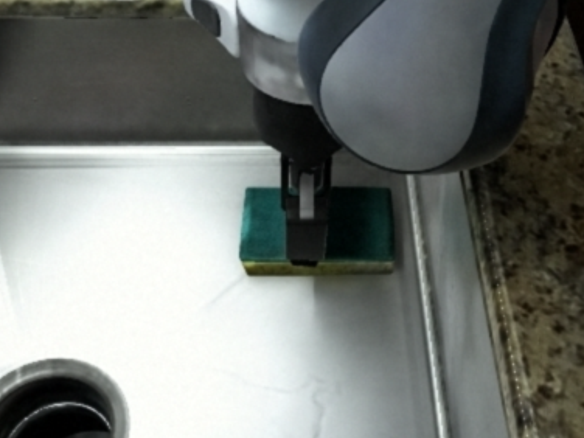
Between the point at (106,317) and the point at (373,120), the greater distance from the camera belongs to the point at (106,317).
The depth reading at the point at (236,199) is six hundred fifty-eight millimetres.
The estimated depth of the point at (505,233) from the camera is four hundred thirty-eight millimetres.
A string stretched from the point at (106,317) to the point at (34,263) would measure seventy-nine millimetres.
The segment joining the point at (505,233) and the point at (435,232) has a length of one hundred thirty-six millimetres.
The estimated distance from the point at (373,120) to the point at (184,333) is three hundred seventeen millimetres.
